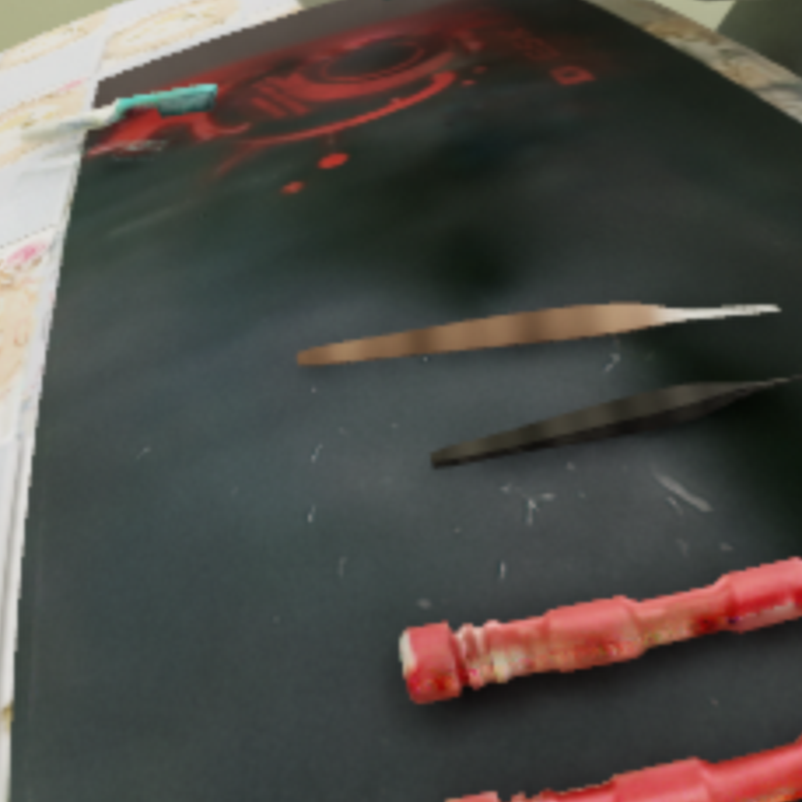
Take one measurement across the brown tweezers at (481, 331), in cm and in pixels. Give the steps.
Actual size ≈ 11.9 cm
Opposite edges: (301, 350), (714, 308)
Size in the image = √((714 - 301)² + (350 - 308)²) = 415 px
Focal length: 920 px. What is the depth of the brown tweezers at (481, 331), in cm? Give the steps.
Distance from the camera = focal length × actual size / size in the image = 920 × 11.9 / 415 = 26.4 cm
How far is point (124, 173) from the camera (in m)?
0.413
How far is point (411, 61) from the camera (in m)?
0.433
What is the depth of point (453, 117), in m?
0.370
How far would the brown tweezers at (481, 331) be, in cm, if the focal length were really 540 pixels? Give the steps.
Distance from the camera = focal length × actual size / size in the image = 540 × 11.9 / 415 = 15.5 cm
